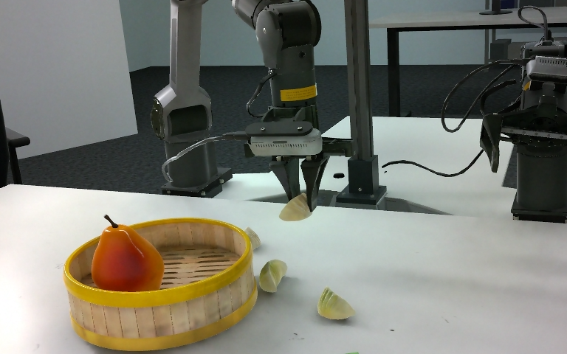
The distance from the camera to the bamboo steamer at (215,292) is 72.2 centimetres.
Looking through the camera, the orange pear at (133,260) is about 73.0 centimetres away.
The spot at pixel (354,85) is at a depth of 111.7 centimetres.
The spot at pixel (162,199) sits 118.1 centimetres from the camera.
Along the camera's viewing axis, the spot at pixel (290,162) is 85.6 centimetres out.
